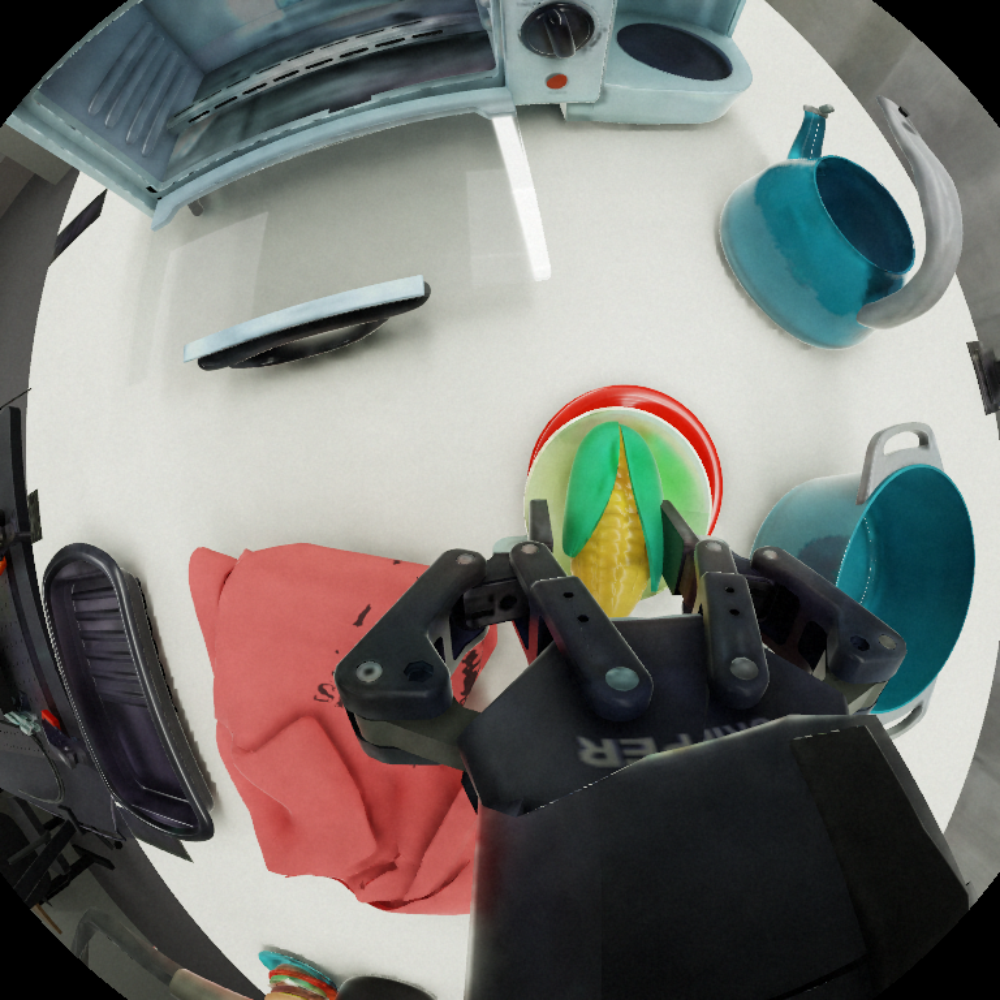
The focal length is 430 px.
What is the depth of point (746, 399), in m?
0.21
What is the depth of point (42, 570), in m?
0.24
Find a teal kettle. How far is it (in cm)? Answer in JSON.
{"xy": [822, 281], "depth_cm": 15.3}
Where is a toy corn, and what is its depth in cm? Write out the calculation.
Location: (619, 529)
Edges: (564, 518), (661, 518)
Apparent span = 661 - 564 = 97 px
True span: about 3.7 cm
Distance = focal length * true span / apparent span = 430 * 3.7 / 97 = 16.4 cm
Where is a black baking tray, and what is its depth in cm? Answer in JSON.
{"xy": [120, 636], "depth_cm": 23.0}
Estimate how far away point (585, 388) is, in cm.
21.1
